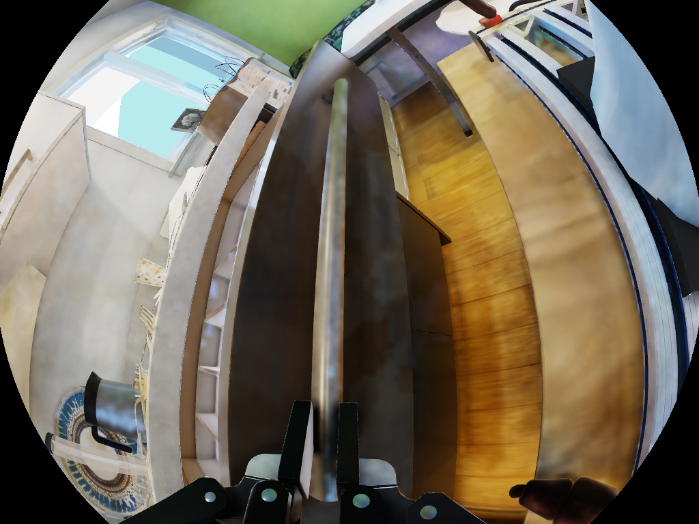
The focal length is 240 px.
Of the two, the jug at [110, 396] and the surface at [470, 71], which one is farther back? The jug at [110, 396].
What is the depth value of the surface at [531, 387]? About 568 mm.
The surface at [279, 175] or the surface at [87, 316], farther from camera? The surface at [87, 316].
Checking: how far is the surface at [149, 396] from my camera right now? About 167 mm.
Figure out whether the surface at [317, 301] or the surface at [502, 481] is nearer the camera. The surface at [317, 301].
